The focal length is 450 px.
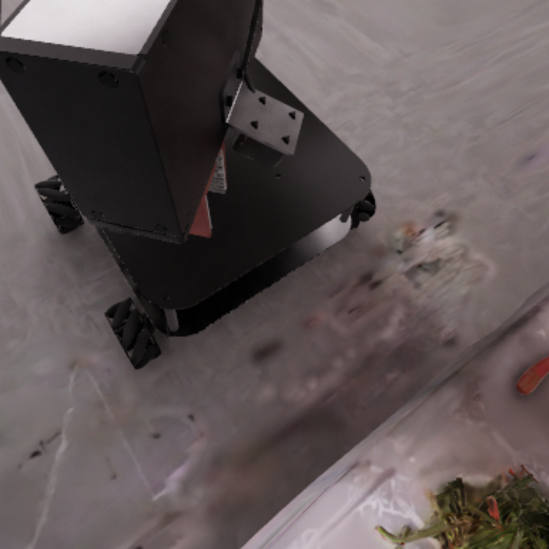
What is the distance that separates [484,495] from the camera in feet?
1.109

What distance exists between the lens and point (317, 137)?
1.006m

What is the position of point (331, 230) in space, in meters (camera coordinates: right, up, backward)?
(0.135, 0.117, -1.112)

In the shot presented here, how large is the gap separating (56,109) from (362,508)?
0.307m

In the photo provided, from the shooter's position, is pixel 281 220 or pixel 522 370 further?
pixel 281 220

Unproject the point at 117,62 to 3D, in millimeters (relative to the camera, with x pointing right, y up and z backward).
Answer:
(-39, 52, -101)

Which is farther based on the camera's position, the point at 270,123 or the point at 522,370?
the point at 522,370

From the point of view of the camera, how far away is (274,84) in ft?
3.481

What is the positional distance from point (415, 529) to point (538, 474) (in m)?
0.096

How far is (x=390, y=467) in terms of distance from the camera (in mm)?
337

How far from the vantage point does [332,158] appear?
0.985 metres

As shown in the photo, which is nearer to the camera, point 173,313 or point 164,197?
point 164,197

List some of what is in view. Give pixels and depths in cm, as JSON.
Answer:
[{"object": "red chili", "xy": [522, 384], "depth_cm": 36.2}]

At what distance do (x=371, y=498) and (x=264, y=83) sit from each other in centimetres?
96.3

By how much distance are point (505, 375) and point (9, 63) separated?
0.382 m

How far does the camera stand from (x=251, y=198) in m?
0.919

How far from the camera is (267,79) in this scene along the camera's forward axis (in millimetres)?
1067

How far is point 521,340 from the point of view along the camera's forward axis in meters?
0.386
